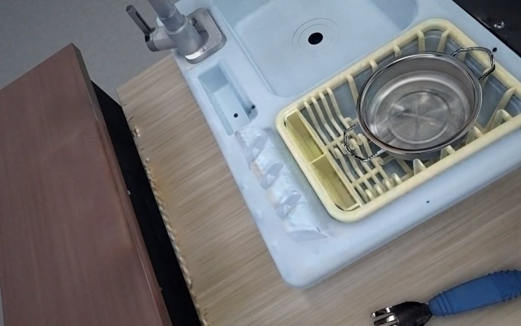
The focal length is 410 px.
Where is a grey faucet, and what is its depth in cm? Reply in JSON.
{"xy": [165, 34], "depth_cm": 45.5}
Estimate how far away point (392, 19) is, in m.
0.471
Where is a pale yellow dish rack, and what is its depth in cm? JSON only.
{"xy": [299, 142], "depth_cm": 38.6}
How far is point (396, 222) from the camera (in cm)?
32.6
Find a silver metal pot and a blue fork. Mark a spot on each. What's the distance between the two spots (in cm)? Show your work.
Silver metal pot: at (392, 111), depth ~ 39.3 cm
Blue fork: at (408, 314), depth ~ 36.8 cm
Offset in the image plane ~ 18.4 cm
Depth offset = 39.3 - 36.8 = 2.5 cm
Straight-line distance = sqrt(offset in the image plane**2 + depth offset**2) = sqrt(18.4**2 + 2.5**2) = 18.6 cm
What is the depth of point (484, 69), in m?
0.355
